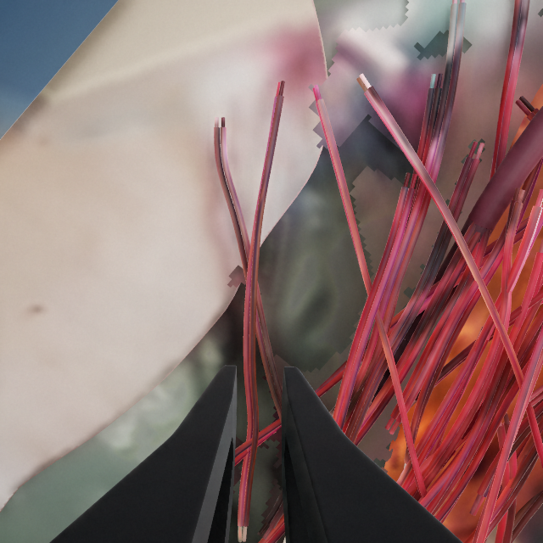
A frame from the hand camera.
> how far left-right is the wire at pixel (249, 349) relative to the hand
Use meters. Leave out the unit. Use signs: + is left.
0.003
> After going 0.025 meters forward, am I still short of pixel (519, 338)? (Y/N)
N.
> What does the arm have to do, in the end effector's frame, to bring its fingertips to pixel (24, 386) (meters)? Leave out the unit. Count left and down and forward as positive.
0.062, 0.014, 0.016
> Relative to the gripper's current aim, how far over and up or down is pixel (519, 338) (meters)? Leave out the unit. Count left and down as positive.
-0.062, -0.005
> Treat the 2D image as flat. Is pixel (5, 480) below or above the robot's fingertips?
Below.
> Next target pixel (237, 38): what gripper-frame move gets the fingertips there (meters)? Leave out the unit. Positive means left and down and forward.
0.005, -0.067, 0.049
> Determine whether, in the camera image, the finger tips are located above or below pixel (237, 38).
Below.
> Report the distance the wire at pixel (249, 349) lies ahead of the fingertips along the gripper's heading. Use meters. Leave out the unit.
0.018
